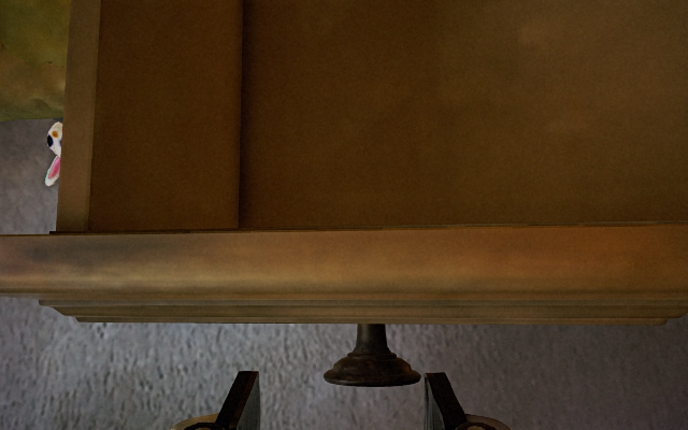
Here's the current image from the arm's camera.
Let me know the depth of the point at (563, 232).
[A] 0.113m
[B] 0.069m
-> A
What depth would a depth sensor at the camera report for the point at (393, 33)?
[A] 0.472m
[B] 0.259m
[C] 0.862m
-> B
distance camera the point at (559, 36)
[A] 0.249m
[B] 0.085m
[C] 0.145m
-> A
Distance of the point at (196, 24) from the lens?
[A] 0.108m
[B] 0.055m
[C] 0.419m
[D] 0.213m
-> D
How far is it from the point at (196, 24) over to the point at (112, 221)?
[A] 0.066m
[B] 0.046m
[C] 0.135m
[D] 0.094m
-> D
